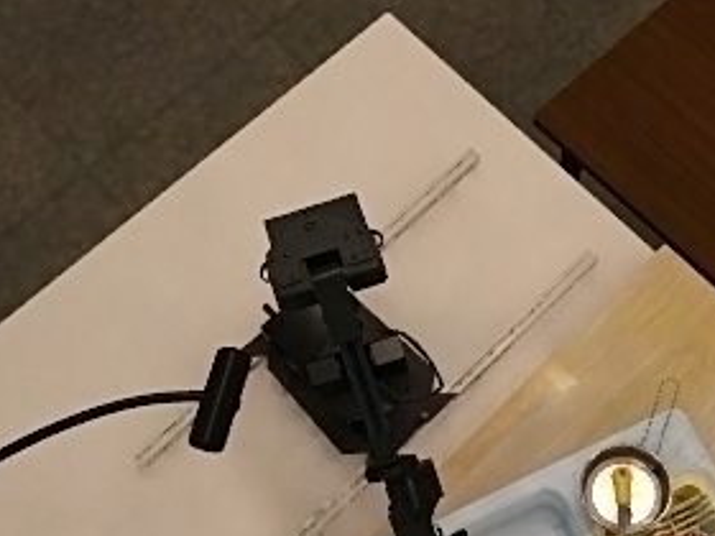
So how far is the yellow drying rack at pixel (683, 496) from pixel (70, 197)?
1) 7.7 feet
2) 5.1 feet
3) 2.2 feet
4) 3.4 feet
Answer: 2) 5.1 feet
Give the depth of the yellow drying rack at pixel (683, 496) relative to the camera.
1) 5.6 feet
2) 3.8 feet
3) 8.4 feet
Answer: 2) 3.8 feet
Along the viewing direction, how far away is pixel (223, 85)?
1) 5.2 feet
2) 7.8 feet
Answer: 2) 7.8 feet
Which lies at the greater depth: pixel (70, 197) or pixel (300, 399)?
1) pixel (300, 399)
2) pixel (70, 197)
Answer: 2) pixel (70, 197)
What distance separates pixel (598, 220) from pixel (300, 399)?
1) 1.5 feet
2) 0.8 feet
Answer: 1) 1.5 feet
